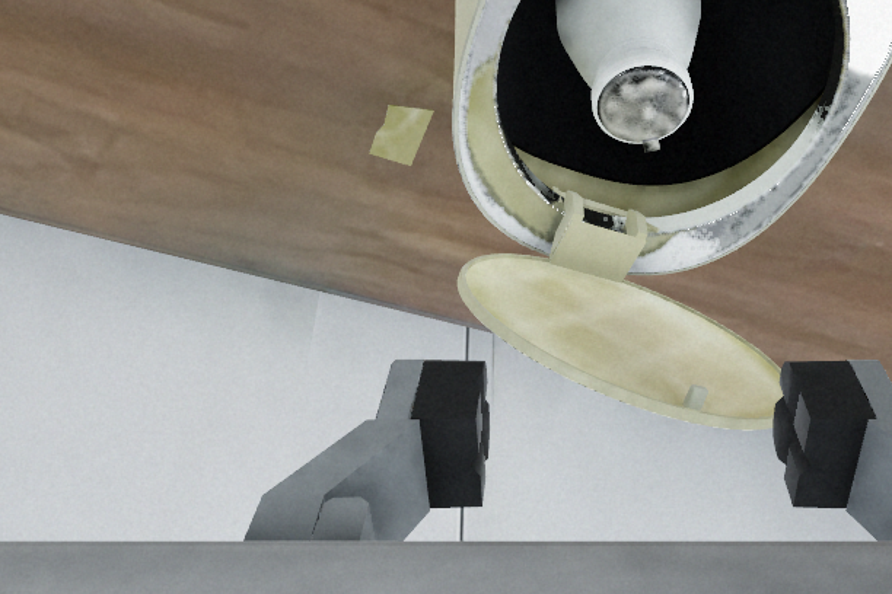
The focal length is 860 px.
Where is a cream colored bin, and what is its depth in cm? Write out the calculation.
Location: (583, 307)
Edges: (452, 116), (858, 118)
Size in pixels = √((858 - 452)² + (118 - 116)²) = 406 px
Real size ≈ 12.4 cm
Depth = focal length × real size / size in pixels = 860 × 12.4 / 406 = 26.3 cm
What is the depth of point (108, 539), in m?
0.48
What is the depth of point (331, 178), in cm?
46.7
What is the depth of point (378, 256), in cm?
51.7
